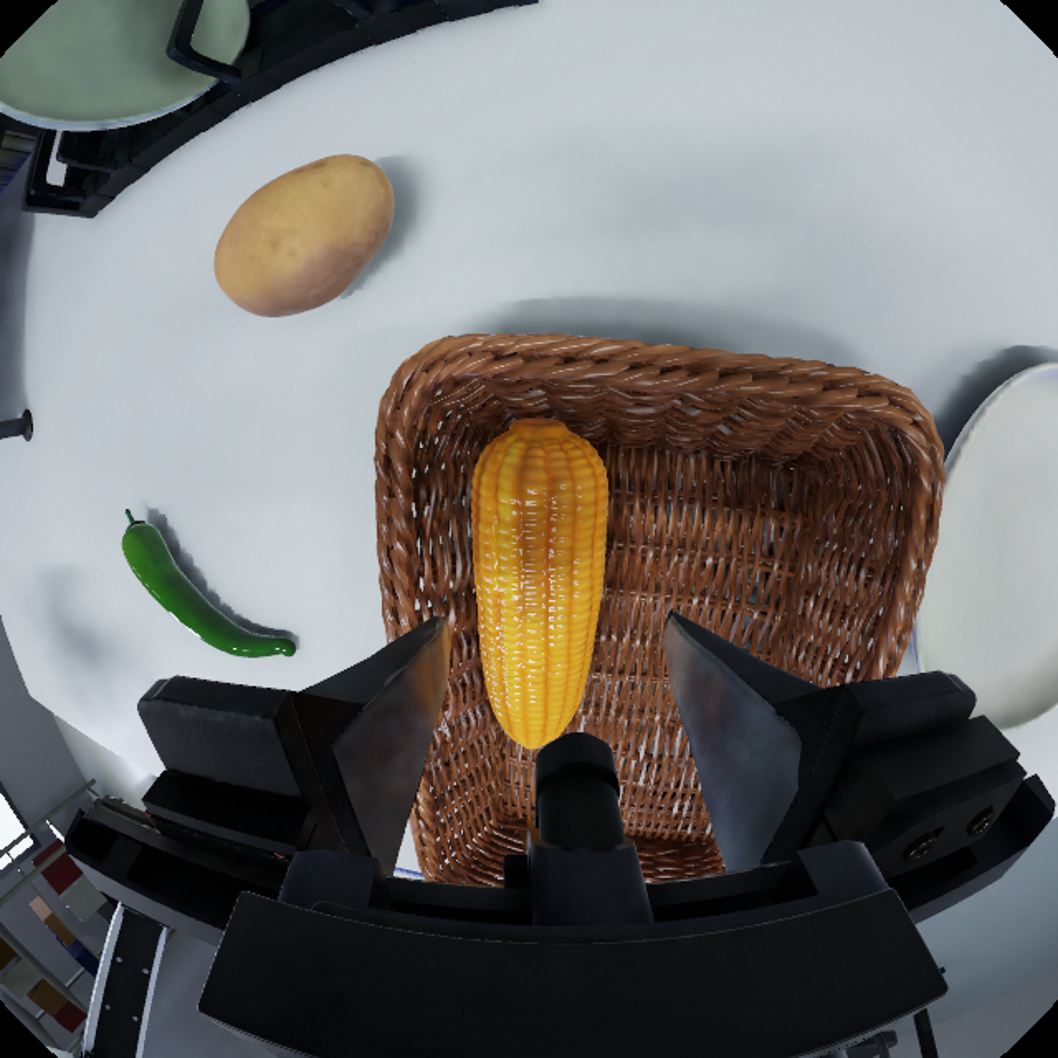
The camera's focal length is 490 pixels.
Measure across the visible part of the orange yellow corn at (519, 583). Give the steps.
True size ≈ 4.5 cm
Edge pixels: (474, 583), (603, 583)
Size in pixels = 603 - 474 = 129 px
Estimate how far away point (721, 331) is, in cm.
18.0
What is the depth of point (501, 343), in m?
0.14
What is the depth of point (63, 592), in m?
0.35
